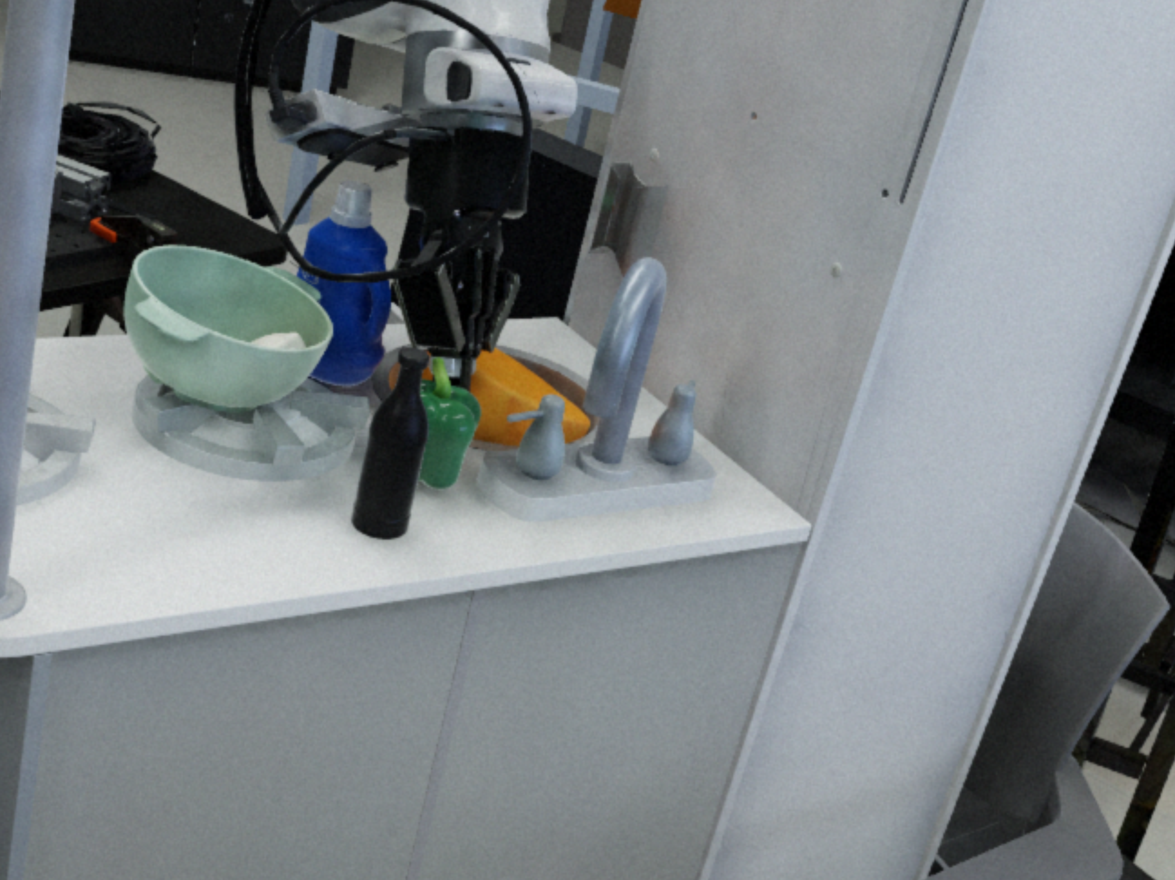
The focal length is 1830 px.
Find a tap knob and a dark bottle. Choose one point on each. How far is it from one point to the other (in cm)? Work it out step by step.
Tap knob: pixel (678, 415), depth: about 112.4 cm
Dark bottle: pixel (399, 444), depth: about 97.7 cm
Offset across the image: about 15.6 cm
Depth offset = 112.4 - 97.7 = 14.7 cm
Total distance = sqrt(offset across the image^2 + depth offset^2) = sqrt(15.6^2 + 14.7^2) = 21.4 cm
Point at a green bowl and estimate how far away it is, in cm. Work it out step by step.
Location: (194, 330)
Opposite edges: (125, 305), (320, 360)
Apparent size = sqrt((320 - 125)^2 + (360 - 305)^2) = 203 px
Real size: about 11.1 cm
Distance = focal length * real size / apparent size = 1830 * 11.1 / 203 = 100.1 cm
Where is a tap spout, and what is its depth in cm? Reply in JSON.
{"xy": [630, 303], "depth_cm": 99.1}
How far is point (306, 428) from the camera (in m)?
1.076
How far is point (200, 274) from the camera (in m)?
1.093
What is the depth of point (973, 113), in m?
1.057
